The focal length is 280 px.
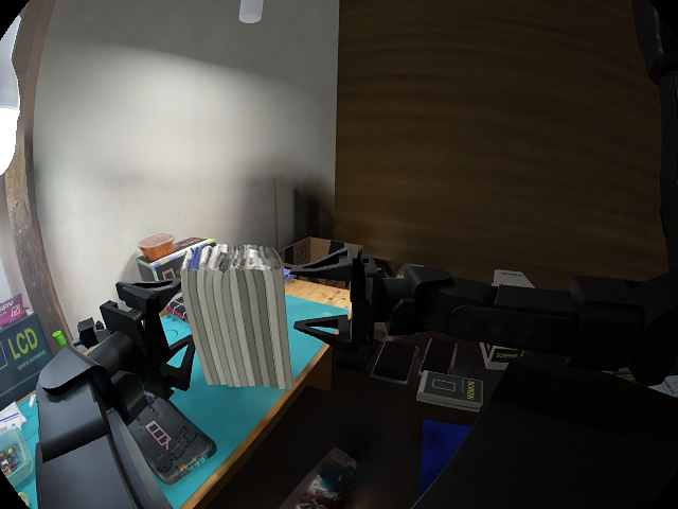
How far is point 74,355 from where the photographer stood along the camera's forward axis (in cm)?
14.0

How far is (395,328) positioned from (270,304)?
0.507 feet

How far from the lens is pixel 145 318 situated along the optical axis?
19.9cm

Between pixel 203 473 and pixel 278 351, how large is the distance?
0.161 metres

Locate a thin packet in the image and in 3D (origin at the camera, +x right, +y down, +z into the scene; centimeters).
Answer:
(231, 361), at (-12.8, 12.6, 29.4)

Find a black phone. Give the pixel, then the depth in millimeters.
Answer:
(443, 349), 746 millimeters

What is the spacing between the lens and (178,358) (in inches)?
13.48

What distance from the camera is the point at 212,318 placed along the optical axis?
273 mm

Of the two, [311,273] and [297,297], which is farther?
[297,297]

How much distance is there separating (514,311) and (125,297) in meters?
0.400

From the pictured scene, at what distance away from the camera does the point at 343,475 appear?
0.381 meters

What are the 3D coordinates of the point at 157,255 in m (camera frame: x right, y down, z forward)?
(-0.363, 0.001, 0.470)

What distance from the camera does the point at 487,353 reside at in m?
0.674

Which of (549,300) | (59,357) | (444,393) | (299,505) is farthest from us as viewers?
(444,393)

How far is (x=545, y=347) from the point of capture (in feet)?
0.762

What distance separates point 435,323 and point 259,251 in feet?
0.759

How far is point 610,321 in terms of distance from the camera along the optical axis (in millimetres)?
177

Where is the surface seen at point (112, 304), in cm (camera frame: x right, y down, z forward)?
(-21.5, 4.8, 19.8)

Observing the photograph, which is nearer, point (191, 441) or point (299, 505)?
point (191, 441)
